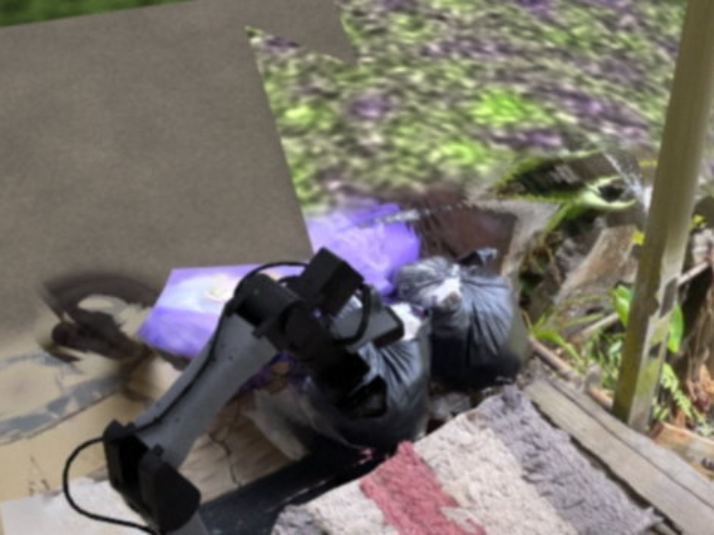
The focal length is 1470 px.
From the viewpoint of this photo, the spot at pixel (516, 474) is 216 centimetres away.
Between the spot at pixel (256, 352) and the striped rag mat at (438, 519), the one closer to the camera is the spot at pixel (256, 352).
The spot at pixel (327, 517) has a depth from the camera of 212 centimetres.
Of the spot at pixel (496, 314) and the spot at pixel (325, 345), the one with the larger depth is the spot at pixel (496, 314).
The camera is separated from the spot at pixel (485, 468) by 217 centimetres.
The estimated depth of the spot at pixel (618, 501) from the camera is 212 centimetres.
